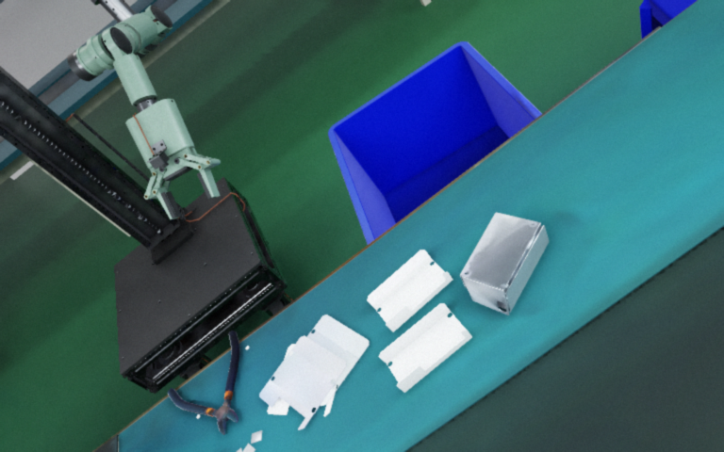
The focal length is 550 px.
Query: Between the point at (83, 362) and the silver metal case at (501, 256), what's closest to the camera?
Result: The silver metal case at (501, 256).
Query: Compute the depth of the folded white panel at (418, 361) in camera coordinates.
Result: Approximately 63 centimeters.
Query: I'd like the distance from the camera to the point at (10, 102).
Result: Approximately 153 centimeters.
Query: Is the camera more than 88 centimeters away from the point at (549, 241)? Yes or no?
Result: No.
